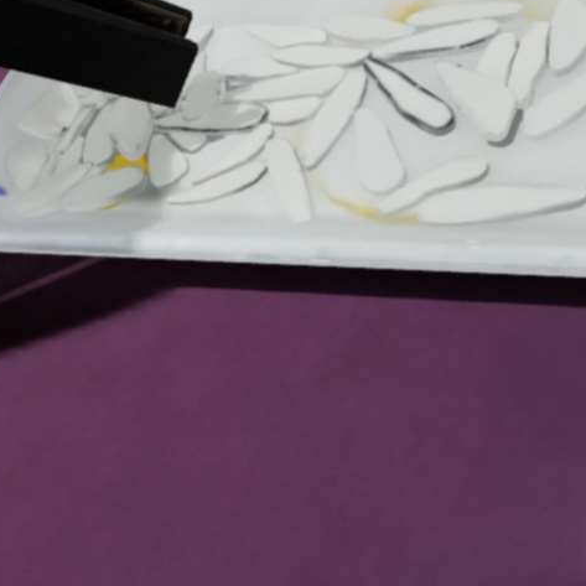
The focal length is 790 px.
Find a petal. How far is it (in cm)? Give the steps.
Position in the image: (218, 191)
Endpoints: (177, 204), (267, 168)
Size in pixels = √((267 − 177)² + (204 − 168)²) = 97 px
True size ≈ 3.5 cm
Depth = focal length × true size / size in pixels = 790 × 3.5 / 97 = 28.5 cm
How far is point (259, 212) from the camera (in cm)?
27.5
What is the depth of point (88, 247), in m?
0.261
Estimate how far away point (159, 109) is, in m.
0.320
